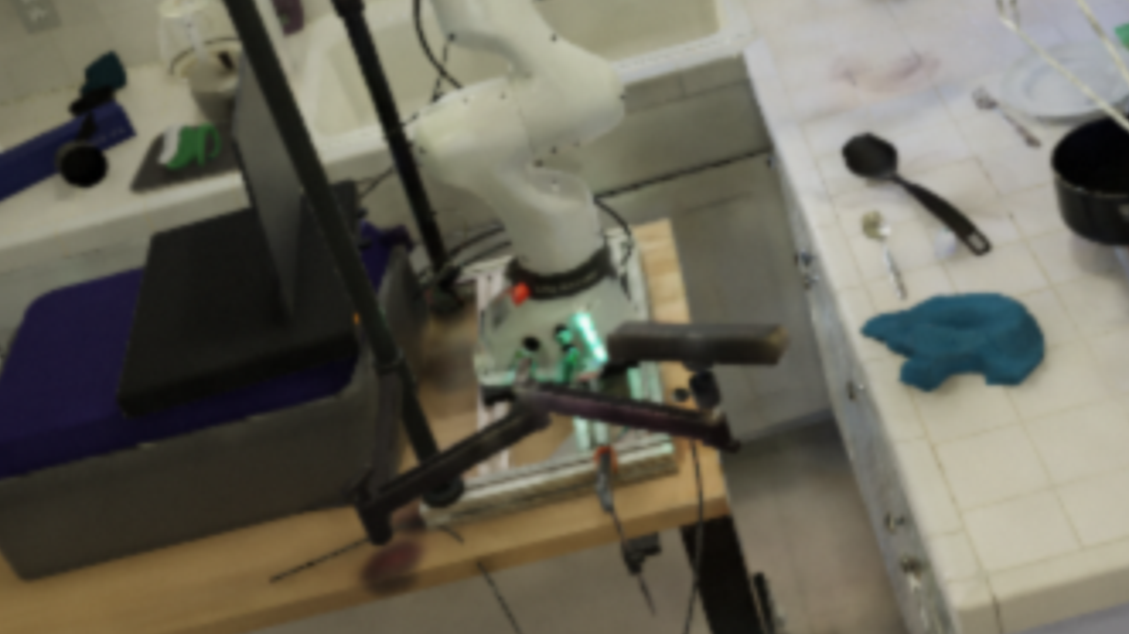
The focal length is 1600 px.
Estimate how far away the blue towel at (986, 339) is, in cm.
192.8
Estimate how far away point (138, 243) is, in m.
2.753
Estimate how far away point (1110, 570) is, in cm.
158.7
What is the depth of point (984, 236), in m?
2.074
